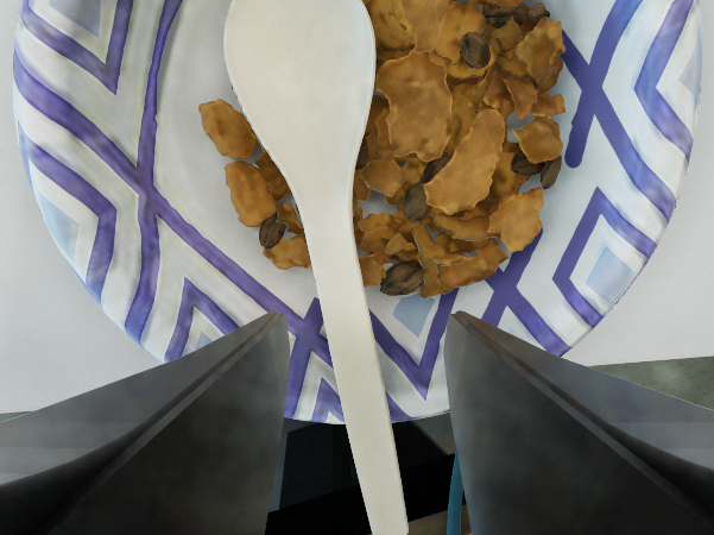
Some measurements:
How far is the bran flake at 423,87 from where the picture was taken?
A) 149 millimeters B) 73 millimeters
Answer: A
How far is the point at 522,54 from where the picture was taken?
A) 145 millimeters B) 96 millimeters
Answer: A
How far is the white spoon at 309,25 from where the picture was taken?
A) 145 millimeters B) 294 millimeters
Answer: A
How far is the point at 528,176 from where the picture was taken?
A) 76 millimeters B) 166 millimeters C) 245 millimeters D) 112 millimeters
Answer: B
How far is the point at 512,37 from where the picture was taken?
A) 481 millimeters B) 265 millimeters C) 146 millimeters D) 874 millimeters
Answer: C
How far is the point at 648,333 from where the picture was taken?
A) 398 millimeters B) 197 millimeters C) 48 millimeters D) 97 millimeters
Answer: B
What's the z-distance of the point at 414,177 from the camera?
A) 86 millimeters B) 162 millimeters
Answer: B
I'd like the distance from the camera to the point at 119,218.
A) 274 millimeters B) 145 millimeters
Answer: B
